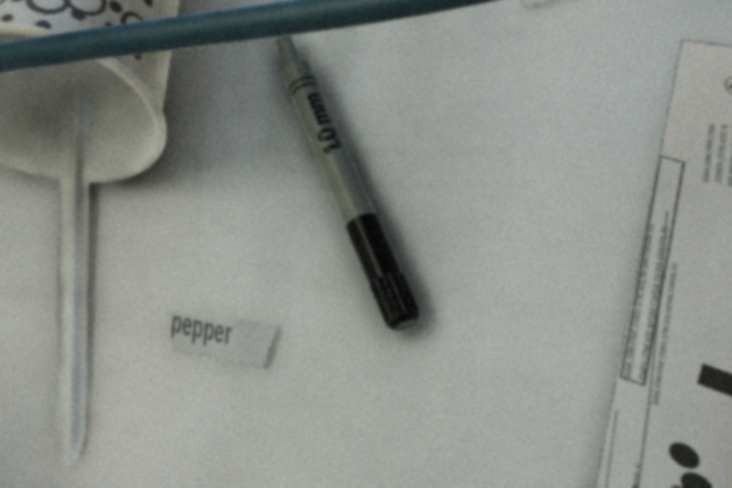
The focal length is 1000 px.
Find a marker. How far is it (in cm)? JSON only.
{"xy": [318, 118], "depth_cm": 37.8}
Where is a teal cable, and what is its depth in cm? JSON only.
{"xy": [177, 30], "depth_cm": 24.6}
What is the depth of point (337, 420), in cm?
34.0
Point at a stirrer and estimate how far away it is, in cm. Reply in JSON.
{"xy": [75, 360], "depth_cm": 35.4}
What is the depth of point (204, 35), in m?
0.243
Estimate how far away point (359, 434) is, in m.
0.337
